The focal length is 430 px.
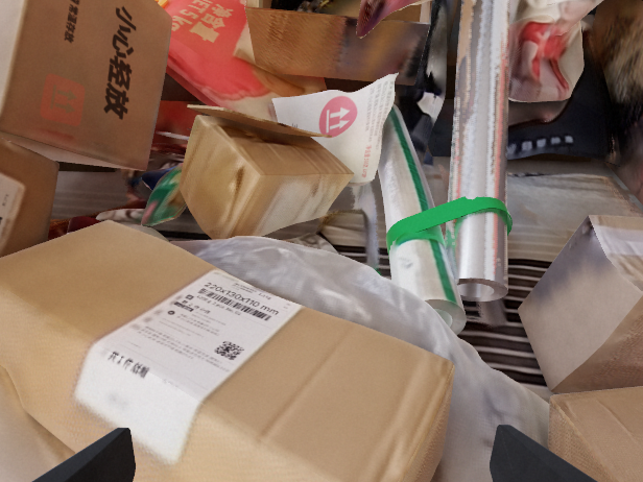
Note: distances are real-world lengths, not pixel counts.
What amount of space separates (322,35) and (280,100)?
10.8cm

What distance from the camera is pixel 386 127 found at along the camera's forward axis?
64.6cm

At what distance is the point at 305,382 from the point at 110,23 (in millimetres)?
430

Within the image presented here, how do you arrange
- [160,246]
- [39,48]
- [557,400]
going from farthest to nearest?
[39,48], [160,246], [557,400]

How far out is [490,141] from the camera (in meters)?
0.460

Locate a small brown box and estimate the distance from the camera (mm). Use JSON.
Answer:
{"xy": [275, 166], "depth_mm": 413}

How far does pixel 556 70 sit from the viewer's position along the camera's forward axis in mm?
617

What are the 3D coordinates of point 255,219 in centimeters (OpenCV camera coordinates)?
(-6.5, -2.1, 42.7)

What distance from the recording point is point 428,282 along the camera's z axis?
385 mm

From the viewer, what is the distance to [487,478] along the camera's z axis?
0.276 metres

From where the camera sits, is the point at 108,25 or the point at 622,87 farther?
the point at 622,87

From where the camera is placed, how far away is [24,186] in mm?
393

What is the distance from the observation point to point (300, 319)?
0.275 m

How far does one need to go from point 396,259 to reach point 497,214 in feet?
0.354

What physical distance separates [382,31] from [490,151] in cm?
25.6

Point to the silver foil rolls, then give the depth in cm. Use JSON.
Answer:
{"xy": [482, 19], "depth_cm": 54.7}

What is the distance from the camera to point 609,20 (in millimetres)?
689

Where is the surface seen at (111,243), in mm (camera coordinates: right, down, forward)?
(-163, 2, 334)

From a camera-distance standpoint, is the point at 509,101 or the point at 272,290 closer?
the point at 272,290
